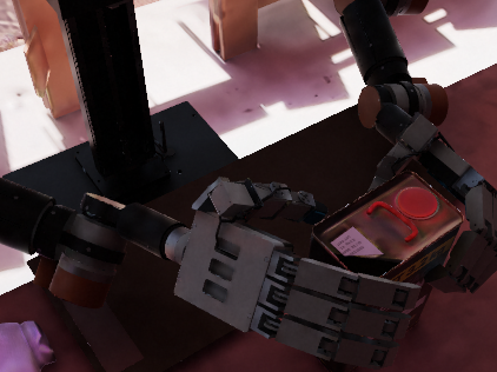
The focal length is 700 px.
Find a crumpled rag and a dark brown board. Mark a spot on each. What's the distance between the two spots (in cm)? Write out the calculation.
Crumpled rag: at (4, 357), depth: about 90.1 cm
Dark brown board: at (105, 331), depth: about 94.3 cm
Difference in the image plane: about 12.3 cm
Depth difference = 94.3 - 90.1 = 4.2 cm
Straight-line distance = sqrt(difference in the image plane^2 + depth difference^2) = sqrt(12.3^2 + 4.2^2) = 13.0 cm
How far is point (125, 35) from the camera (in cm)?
141.0
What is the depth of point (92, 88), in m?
1.47
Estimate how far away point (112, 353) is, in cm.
92.5
